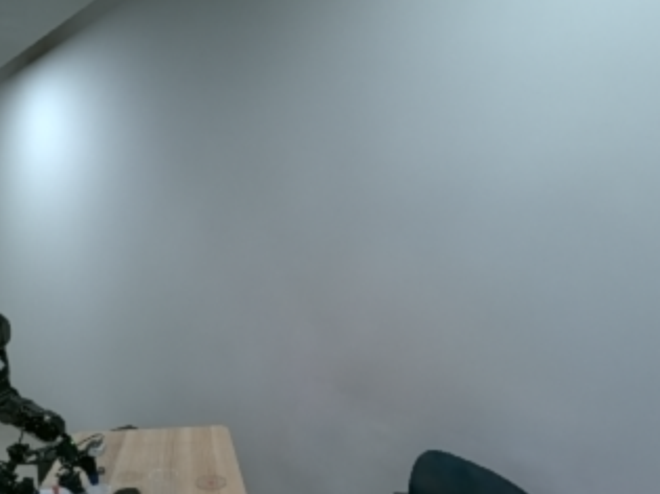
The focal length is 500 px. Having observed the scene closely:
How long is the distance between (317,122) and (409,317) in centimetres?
78.4

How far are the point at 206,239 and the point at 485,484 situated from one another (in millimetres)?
1505

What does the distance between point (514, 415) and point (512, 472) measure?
174 millimetres

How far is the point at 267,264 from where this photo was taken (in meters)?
2.089

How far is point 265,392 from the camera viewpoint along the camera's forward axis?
2.085 m

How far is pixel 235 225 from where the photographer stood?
2.189m

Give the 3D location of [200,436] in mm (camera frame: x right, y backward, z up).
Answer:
(-488, -1713, -705)

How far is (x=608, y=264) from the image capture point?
4.833 ft

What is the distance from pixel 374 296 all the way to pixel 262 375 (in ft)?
2.074

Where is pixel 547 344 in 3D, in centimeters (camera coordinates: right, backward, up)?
(57.3, -153.2, -29.1)

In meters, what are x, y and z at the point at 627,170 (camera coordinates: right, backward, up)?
(0.687, -1.468, 0.158)

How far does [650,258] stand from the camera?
56.30 inches

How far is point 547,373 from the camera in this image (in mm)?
1527

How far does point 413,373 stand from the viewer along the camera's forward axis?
1.733m

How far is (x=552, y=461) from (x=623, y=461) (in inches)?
6.38

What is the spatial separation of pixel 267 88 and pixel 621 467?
1706 mm

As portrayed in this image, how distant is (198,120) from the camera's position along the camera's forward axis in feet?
7.623

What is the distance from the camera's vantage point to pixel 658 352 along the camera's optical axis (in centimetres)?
140.5
